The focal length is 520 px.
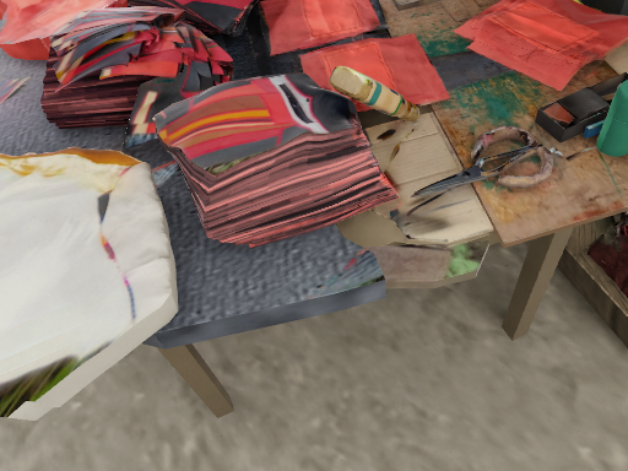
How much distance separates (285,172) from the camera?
69.4 cm

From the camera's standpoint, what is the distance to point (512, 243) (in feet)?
2.40

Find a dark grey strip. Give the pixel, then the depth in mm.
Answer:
(477, 64), 972 mm

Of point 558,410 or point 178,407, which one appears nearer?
point 558,410

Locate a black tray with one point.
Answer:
(552, 122)

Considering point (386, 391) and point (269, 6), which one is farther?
point (386, 391)

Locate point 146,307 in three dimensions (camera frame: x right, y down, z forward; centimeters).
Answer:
(-21.3, 9.1, 65.5)

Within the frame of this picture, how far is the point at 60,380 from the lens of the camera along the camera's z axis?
612mm

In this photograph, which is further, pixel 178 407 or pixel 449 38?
pixel 178 407

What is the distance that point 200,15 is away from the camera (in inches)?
41.26

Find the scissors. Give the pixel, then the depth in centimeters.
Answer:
(524, 153), 80.7 centimeters

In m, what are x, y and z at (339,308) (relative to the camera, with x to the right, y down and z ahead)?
(0.036, 0.104, 0.736)

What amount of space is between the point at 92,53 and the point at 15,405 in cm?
58.6

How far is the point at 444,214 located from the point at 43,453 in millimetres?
1285

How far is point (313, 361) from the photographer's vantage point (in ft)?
4.80

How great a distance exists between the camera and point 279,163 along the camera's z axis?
0.69 metres

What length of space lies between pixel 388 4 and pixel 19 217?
85.8 centimetres

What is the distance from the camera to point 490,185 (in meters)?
0.79

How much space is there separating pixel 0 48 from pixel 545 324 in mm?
1566

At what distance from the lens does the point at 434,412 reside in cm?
133.6
